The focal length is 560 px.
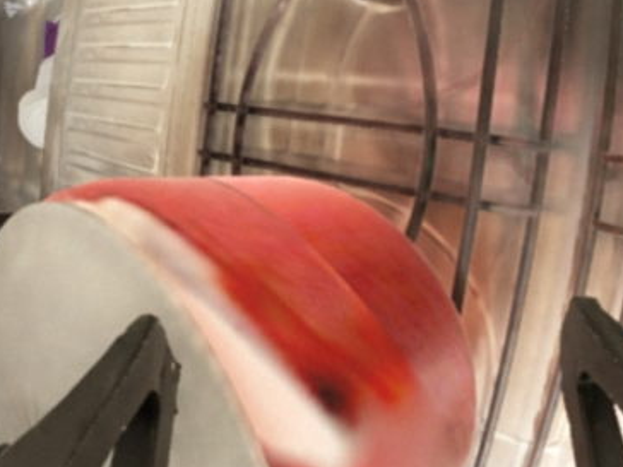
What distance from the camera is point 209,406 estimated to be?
0.129 meters

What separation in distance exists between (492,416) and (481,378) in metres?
0.026

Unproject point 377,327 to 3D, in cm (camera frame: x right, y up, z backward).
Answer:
(2.0, -2.9, -17.2)

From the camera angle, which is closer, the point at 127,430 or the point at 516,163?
the point at 127,430

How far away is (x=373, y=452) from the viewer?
148mm

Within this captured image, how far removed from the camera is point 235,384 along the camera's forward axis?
0.440 feet

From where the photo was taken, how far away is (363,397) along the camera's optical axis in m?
0.152

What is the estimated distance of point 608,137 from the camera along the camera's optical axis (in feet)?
0.685

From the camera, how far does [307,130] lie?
0.324 meters

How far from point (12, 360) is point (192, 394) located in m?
0.085

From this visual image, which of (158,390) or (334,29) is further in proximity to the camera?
(334,29)

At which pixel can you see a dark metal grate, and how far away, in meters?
[521,293], 0.240 meters

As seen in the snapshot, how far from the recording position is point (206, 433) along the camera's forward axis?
12.9cm

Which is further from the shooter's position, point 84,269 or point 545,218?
point 545,218

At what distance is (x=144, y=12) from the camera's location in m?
0.406

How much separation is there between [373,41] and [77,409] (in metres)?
0.262

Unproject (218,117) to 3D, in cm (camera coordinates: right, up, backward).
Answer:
(-6.3, 7.7, -36.4)

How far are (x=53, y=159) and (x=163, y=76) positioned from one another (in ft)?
0.591
